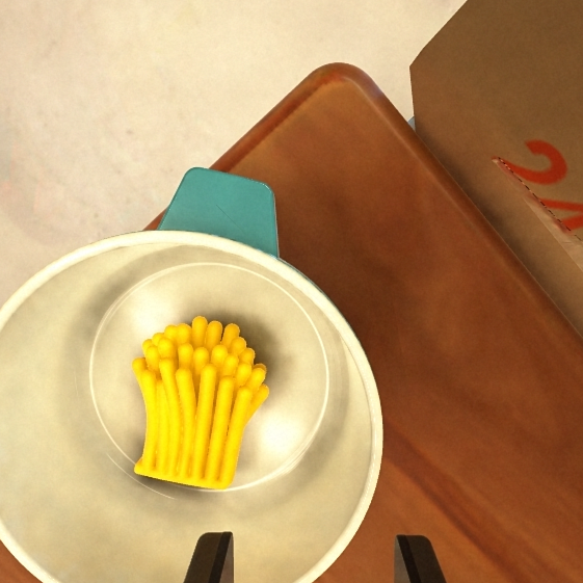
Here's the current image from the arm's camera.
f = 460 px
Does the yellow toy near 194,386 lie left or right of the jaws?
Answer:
left
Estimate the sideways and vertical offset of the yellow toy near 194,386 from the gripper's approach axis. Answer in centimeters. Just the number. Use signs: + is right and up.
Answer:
(-4.4, +1.5)
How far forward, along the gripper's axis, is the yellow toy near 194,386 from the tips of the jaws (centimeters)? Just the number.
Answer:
7.8
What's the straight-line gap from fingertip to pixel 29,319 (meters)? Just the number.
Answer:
0.112
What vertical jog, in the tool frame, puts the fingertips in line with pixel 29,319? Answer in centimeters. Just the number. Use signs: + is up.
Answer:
+4.5
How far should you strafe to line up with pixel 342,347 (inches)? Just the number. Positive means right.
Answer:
+0.5
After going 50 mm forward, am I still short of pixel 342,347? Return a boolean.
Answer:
true
